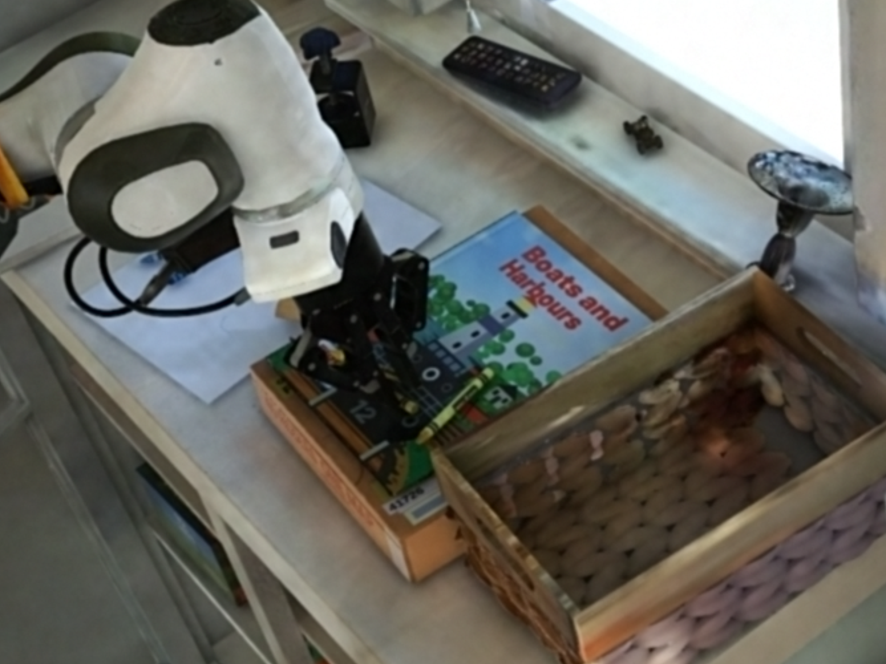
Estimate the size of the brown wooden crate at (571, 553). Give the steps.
Actual size ≈ 31.5 cm
Edge pixels: (499, 600), (866, 358)
Size in pixels = sqrt((866 - 499)^2 + (600 - 358)^2) = 440 px
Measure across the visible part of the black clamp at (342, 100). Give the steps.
Actual size ≈ 12.2 cm
Edge pixels: (322, 27), (356, 147)
Size in pixels = sqrt((356 - 322)^2 + (147 - 27)^2) = 125 px
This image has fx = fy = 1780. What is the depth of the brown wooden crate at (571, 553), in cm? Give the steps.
Depth = focal length * actual size / size in pixels = 1780 * 31.5 / 440 = 127.4 cm
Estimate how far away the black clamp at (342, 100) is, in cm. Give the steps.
Depth = focal length * actual size / size in pixels = 1780 * 12.2 / 125 = 173.7 cm
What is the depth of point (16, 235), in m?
1.713
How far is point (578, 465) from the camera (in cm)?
134.6
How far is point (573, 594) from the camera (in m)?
1.313
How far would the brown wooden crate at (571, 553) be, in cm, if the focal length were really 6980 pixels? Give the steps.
Depth = focal length * actual size / size in pixels = 6980 * 31.5 / 440 = 499.7 cm
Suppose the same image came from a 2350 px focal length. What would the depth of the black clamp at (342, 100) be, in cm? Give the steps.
Depth = focal length * actual size / size in pixels = 2350 * 12.2 / 125 = 229.4 cm
